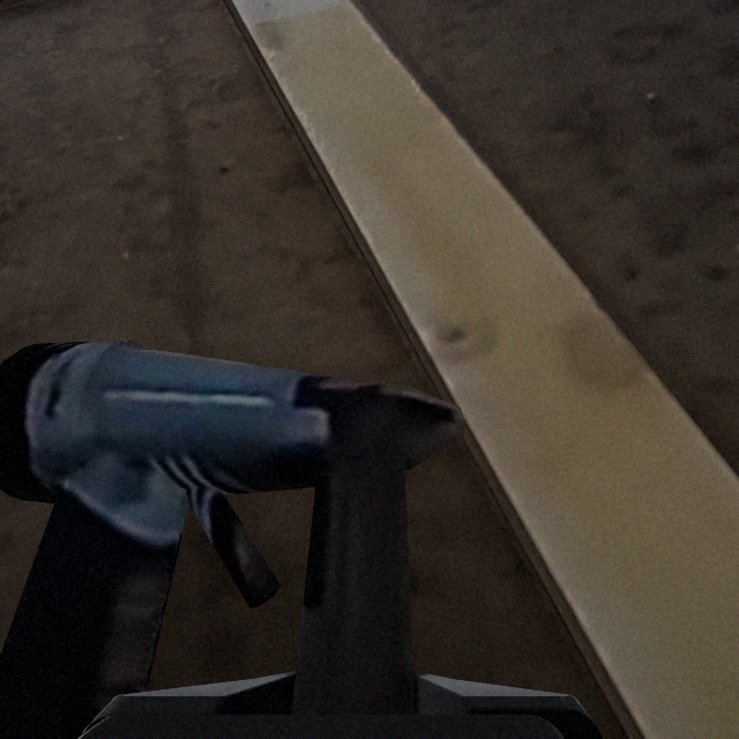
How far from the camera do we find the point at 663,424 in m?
0.200

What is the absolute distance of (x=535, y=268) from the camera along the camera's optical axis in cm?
24.0

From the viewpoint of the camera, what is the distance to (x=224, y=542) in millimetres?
148

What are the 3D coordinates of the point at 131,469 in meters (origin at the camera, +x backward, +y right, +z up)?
(-0.147, -0.068, -0.028)

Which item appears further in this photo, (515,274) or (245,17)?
(245,17)

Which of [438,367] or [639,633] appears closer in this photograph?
[639,633]

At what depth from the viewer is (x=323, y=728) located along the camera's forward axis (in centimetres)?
7.4

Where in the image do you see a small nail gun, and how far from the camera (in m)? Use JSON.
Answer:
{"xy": [110, 435], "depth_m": 0.148}

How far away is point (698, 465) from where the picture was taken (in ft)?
0.627

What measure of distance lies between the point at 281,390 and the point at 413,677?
85 millimetres

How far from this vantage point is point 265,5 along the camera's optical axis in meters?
0.368

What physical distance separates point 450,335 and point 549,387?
4.6 cm

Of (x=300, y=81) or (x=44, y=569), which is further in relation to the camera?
(x=300, y=81)

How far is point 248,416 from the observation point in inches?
5.96

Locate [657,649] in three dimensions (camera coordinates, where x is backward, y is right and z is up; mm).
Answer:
(-162, 90, -88)

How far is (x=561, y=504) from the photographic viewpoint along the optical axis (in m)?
0.186

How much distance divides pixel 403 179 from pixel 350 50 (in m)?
0.127

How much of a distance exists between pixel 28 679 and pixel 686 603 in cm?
18.9
